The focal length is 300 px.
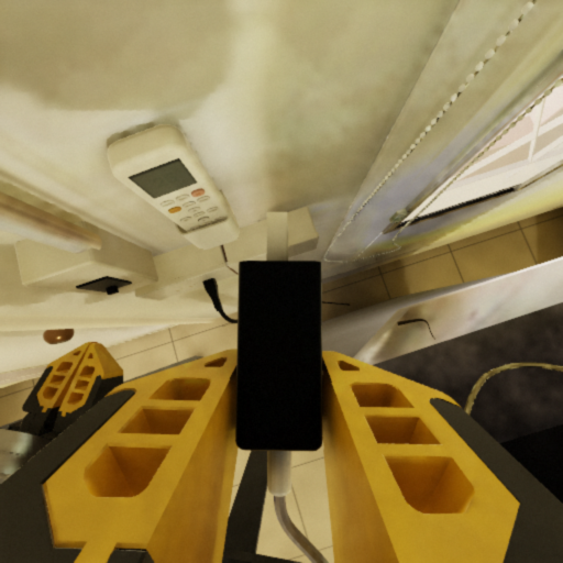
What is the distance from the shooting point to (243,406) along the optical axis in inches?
2.92

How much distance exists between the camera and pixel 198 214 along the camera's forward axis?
252 mm

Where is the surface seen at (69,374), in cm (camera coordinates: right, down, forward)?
(-19.3, 8.5, 26.9)

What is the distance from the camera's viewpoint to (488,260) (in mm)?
1598

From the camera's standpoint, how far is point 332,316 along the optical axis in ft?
5.24

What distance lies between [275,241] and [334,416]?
0.05m

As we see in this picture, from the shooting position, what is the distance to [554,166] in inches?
22.81

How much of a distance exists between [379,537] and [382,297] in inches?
64.91

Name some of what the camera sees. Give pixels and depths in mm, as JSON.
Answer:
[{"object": "white air conditioner remote", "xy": [181, 189], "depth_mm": 207}, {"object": "black plug cord", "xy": [214, 298], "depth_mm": 409}, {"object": "wall switch box", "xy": [117, 269], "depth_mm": 278}, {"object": "black charger plug", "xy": [289, 400], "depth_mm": 74}, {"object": "white wall remote holder", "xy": [229, 233], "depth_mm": 308}, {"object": "cable", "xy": [315, 553], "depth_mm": 85}]

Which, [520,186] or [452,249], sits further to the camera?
[452,249]

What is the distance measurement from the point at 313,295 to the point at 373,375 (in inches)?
1.00

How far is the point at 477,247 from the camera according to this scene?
5.278 feet

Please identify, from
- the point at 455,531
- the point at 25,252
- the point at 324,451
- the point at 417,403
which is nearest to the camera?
the point at 455,531

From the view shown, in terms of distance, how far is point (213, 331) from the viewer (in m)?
1.62

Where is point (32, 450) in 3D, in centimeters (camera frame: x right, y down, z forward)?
(-16.7, 11.3, 19.8)

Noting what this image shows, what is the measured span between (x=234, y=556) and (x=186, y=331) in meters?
1.40

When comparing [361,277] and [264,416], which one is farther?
[361,277]

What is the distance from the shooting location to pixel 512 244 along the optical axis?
1602mm
